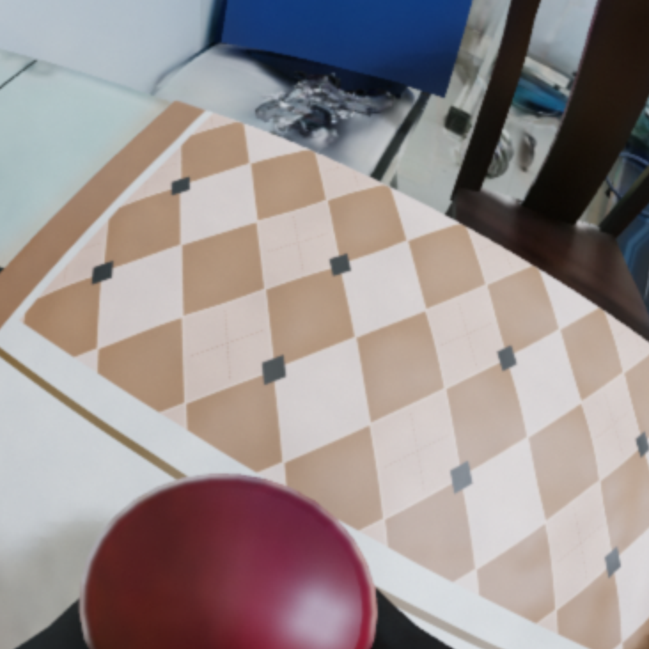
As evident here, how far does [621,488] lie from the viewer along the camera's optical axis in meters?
0.287

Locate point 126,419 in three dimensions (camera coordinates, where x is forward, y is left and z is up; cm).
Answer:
(25.5, 10.4, -5.0)

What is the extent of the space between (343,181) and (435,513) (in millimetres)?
226

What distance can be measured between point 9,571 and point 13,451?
65 millimetres

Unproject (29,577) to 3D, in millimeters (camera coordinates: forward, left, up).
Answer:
(205, 143, -127)

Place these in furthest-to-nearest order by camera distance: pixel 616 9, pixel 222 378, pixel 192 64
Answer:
pixel 192 64, pixel 616 9, pixel 222 378

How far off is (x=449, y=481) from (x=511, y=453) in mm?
45

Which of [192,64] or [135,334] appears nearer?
[135,334]

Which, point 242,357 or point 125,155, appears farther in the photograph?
point 125,155

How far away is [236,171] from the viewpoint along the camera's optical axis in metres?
0.346

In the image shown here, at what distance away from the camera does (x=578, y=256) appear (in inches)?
33.14

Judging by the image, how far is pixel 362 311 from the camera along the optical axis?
311 millimetres

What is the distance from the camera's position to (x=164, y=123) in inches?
14.41

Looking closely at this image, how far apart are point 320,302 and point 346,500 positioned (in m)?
0.117

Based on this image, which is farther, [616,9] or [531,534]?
[616,9]

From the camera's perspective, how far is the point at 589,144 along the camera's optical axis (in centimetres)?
73.8

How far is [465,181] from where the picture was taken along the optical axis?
0.862 meters

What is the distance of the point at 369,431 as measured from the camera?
0.906 feet

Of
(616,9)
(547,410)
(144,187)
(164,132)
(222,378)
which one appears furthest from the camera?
(616,9)

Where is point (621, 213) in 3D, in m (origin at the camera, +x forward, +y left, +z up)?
(0.847, -0.560, 0.204)

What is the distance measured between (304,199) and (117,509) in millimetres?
229

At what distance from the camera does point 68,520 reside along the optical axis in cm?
22.3

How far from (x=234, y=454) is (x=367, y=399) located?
3.12 inches
